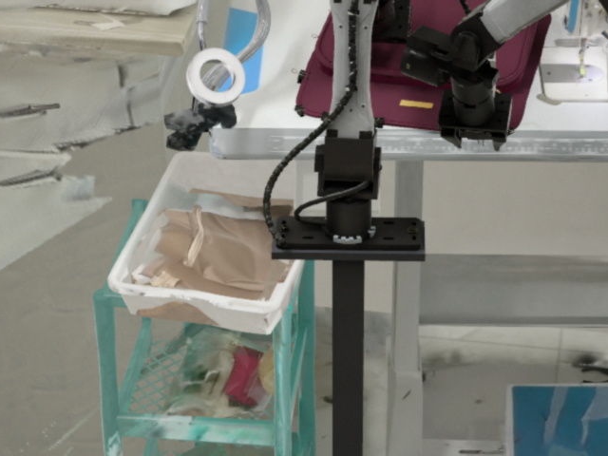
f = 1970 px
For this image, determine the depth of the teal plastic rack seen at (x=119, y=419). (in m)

3.1 metres

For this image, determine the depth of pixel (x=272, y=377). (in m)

3.2 metres

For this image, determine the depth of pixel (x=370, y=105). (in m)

2.6 metres

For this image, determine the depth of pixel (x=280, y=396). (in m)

3.0 metres

